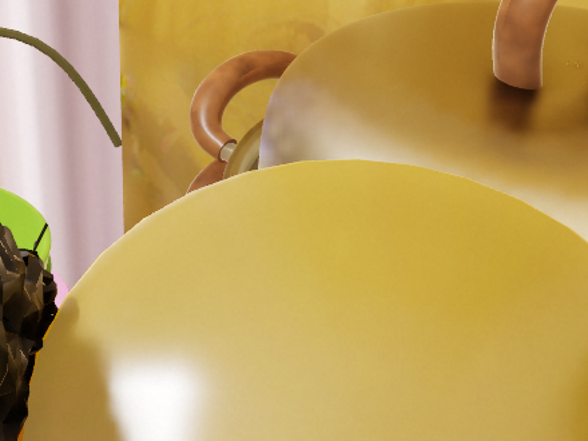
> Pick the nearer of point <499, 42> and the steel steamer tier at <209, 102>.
The nearer one is point <499, 42>.
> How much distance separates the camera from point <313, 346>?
About 7.3 cm from the camera.
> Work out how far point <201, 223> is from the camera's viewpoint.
Estimated at 8.0 cm.
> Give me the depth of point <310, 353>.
Roughly 7.3 cm.
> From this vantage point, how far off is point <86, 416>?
Point <86, 416> sits about 6.8 cm away.
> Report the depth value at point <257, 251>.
About 7.8 cm from the camera.
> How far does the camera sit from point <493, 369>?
Approximately 7.3 cm.
